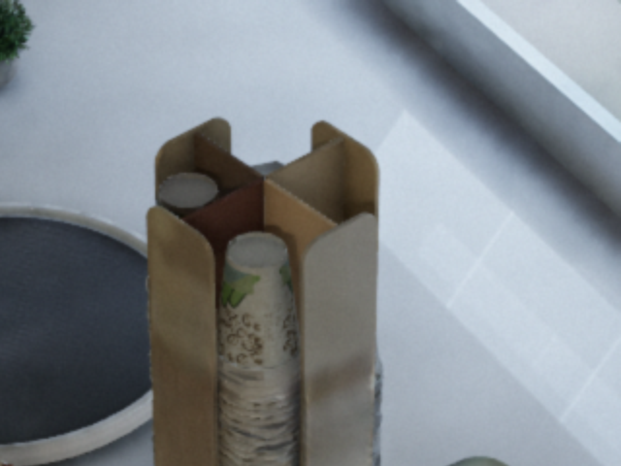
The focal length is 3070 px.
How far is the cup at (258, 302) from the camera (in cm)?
296.1
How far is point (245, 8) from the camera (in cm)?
405.4
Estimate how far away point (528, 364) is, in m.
3.46
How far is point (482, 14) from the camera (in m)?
3.84
